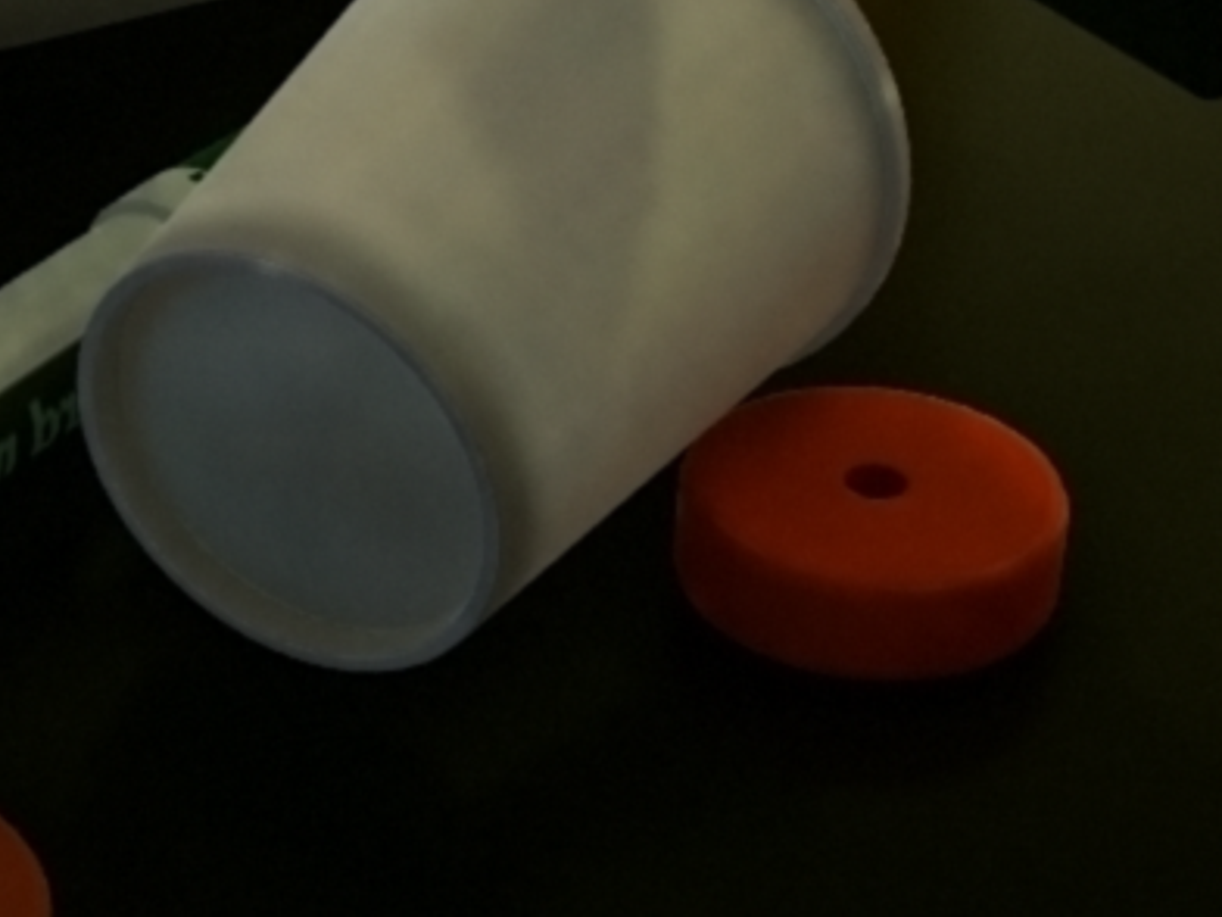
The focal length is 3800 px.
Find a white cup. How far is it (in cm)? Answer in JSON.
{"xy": [494, 169], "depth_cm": 32.5}
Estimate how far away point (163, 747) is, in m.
0.325
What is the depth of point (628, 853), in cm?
31.6
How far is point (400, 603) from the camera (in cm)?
33.3
